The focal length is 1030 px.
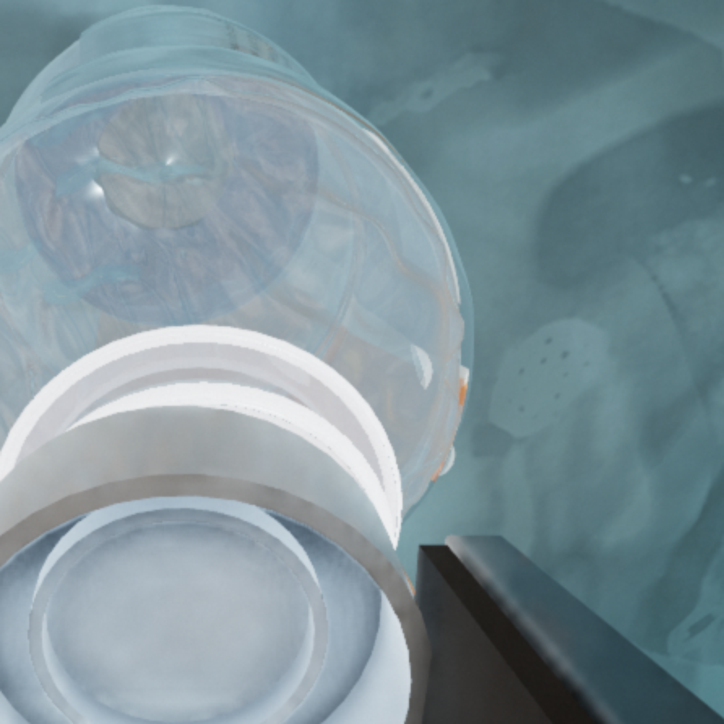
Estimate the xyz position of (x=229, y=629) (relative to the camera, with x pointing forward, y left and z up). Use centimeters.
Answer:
(7.7, 1.0, -2.1)

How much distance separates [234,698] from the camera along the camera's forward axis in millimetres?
79

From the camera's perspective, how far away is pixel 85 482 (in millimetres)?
61

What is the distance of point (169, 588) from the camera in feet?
0.24

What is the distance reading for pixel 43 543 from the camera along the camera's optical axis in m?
0.07

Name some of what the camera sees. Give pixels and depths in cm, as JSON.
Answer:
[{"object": "white bottle cap", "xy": [168, 638], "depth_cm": 7.6}]

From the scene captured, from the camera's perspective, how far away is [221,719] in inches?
3.10

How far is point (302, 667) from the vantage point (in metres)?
0.08

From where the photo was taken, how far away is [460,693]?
0.06 meters

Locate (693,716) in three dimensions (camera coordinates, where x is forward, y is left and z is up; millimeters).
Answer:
(50, -15, -17)

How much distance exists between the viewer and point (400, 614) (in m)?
0.07

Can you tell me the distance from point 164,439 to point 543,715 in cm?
2.9
